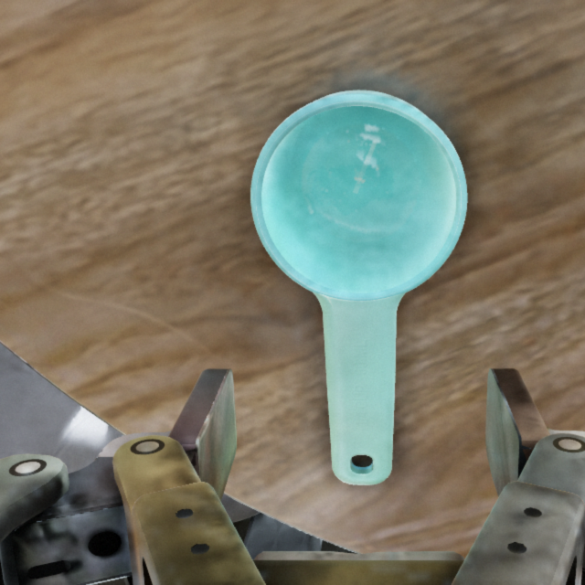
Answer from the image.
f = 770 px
Is the teal measuring scoop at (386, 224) less than 1 in from the gripper's fingertips? Return JSON. Answer: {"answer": false}
What distance separates the point at (417, 394) from the camera (inches)? Return JSON. Answer: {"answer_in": 10.9}
Along the tool's pointing axis, how far past the tip is the point at (2, 108) (inches)? Return JSON. Answer: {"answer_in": 3.4}
